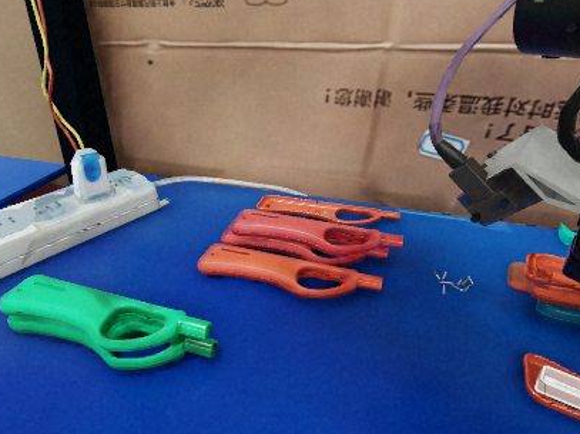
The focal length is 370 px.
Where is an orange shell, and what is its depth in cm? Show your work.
Location: (224, 258)
Opposite edges: (201, 257), (354, 287)
Apparent span = √((354 - 201)² + (287 - 257)²) = 156 px
Real span ≈ 13.0 cm
Depth = focal length · real span / apparent span = 370 · 13.0 / 156 = 30.8 cm
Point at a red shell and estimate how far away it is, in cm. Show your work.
Location: (285, 222)
Opposite edges: (233, 220), (378, 244)
Apparent span = √((378 - 233)² + (244 - 220)²) = 147 px
Real span ≈ 13.1 cm
Depth = focal length · real span / apparent span = 370 · 13.1 / 147 = 33.0 cm
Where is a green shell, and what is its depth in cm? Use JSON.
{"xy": [89, 313], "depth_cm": 24.5}
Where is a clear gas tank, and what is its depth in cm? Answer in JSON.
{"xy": [566, 393], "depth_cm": 21.0}
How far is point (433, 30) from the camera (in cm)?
33.3
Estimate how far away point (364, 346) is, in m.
0.254
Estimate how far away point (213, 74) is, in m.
0.421
